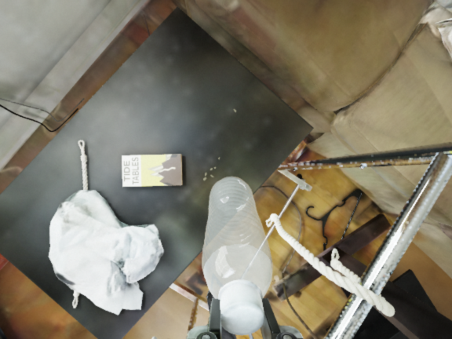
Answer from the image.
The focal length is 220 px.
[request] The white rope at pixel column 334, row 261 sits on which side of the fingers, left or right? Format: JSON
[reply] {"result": "right"}
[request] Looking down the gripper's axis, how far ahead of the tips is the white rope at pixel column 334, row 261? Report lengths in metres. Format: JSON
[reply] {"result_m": 0.233}
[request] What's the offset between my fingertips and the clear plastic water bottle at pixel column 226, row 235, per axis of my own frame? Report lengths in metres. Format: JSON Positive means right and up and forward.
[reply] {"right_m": -0.010, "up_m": 0.051, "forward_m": 0.019}
